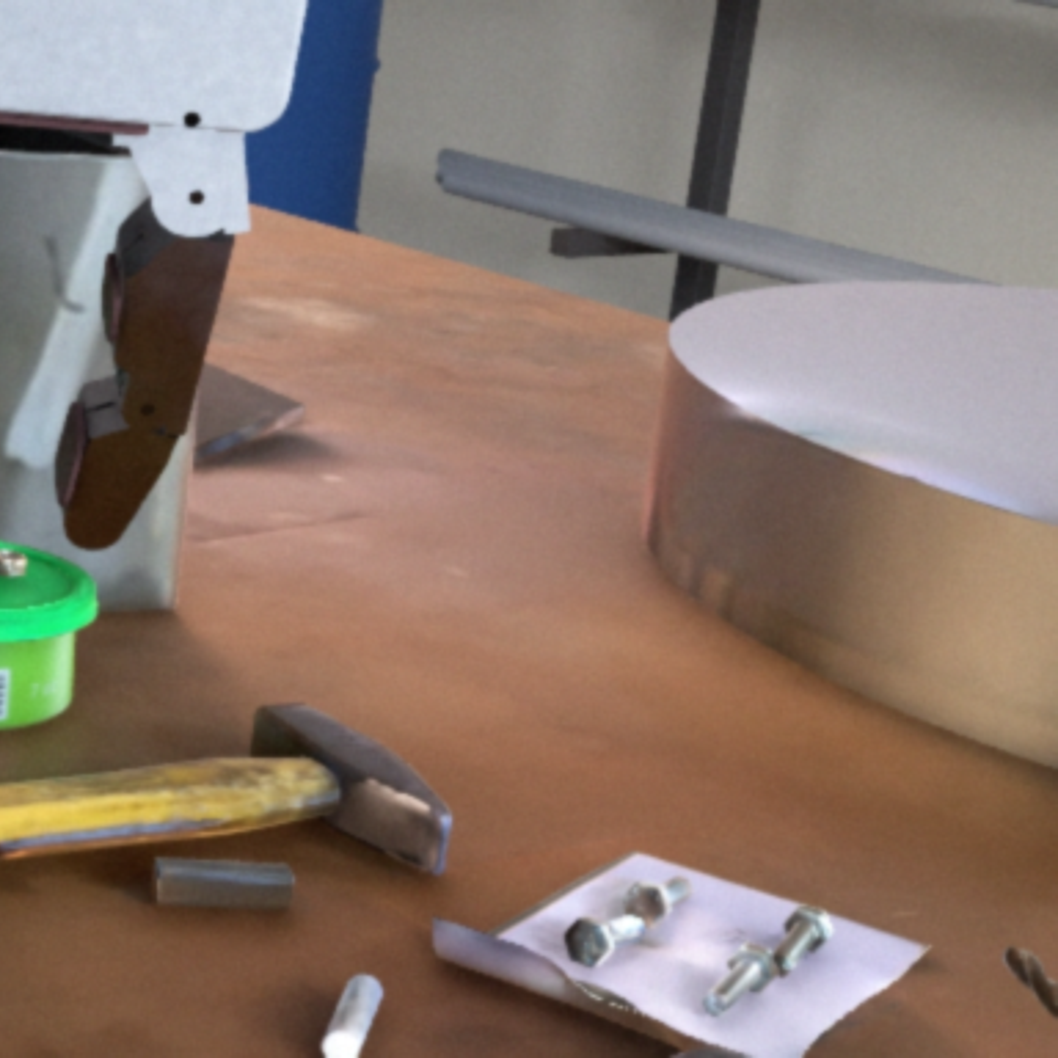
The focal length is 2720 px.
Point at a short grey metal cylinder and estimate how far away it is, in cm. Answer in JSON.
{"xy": [208, 874], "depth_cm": 81.2}
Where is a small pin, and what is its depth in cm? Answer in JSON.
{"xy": [359, 1007], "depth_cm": 74.0}
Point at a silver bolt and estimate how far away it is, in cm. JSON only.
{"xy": [745, 960], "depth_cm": 79.9}
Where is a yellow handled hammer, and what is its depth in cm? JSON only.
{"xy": [282, 783], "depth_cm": 87.0}
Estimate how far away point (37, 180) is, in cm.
101.4
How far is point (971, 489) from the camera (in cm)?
107.0
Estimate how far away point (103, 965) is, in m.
0.770
